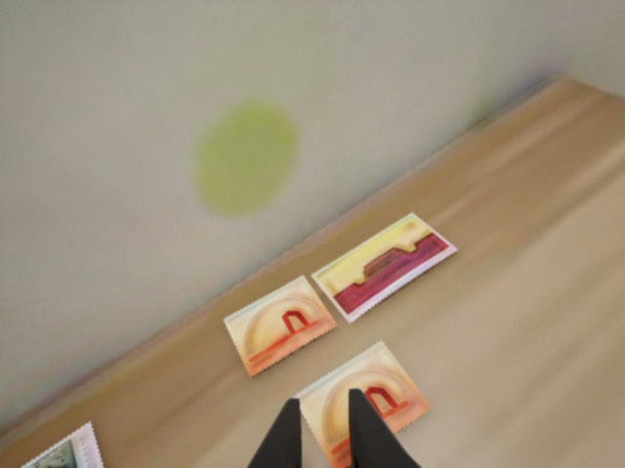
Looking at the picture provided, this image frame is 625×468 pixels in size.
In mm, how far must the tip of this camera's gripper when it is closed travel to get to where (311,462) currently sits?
43

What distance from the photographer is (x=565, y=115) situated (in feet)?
0.763

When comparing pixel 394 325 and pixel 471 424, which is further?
pixel 394 325

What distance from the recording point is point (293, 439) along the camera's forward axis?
0.278 ft

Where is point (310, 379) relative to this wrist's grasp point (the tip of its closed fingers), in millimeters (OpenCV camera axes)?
(-4, 9, 48)

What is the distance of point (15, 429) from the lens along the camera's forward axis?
160mm

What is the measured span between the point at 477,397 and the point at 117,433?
13.4 centimetres

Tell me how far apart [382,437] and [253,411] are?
8.6 cm

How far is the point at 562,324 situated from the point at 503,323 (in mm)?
22

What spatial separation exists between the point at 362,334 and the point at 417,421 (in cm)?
3.8

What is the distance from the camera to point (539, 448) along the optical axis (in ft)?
0.434

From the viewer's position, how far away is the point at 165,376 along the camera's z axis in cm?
16.5

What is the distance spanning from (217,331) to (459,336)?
0.329ft

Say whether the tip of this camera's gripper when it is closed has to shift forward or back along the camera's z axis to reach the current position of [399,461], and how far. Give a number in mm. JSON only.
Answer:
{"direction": "back", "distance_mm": 39}

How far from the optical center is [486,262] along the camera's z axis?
179mm

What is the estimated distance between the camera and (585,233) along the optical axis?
7.14 inches

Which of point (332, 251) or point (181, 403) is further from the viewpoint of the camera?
point (332, 251)

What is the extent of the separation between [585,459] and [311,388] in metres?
0.092

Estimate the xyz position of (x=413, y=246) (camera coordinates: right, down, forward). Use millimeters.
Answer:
(47, 6, 187)

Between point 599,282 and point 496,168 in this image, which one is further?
point 496,168

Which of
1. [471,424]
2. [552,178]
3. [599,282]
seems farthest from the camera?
[552,178]

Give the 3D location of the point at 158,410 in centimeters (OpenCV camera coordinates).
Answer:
(-6.0, 6.9, 15.7)

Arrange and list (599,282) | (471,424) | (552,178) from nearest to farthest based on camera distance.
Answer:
(471,424), (599,282), (552,178)

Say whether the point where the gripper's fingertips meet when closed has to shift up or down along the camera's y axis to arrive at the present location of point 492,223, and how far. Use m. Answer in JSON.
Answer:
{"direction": "up", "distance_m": 0.053}

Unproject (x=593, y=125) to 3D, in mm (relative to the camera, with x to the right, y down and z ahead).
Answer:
(156, -60, 224)

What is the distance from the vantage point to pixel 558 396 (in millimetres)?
141

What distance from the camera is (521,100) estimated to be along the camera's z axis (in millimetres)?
246
